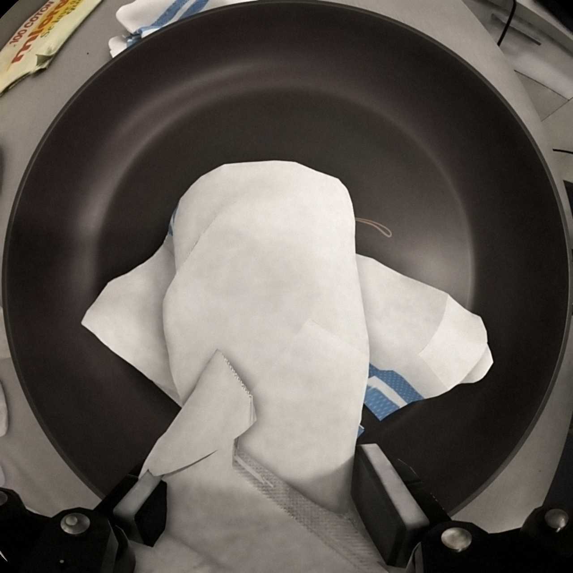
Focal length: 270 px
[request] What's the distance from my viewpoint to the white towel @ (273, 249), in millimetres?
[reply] Approx. 76 mm
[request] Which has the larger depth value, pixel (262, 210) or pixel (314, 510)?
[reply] Pixel (262, 210)
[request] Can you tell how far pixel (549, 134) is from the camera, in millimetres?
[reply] Approx. 626 mm
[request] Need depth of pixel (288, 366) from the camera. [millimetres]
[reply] Approx. 65 mm
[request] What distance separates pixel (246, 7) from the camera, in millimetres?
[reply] Approx. 98 mm
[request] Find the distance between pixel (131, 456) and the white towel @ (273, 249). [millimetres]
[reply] Approx. 139 mm
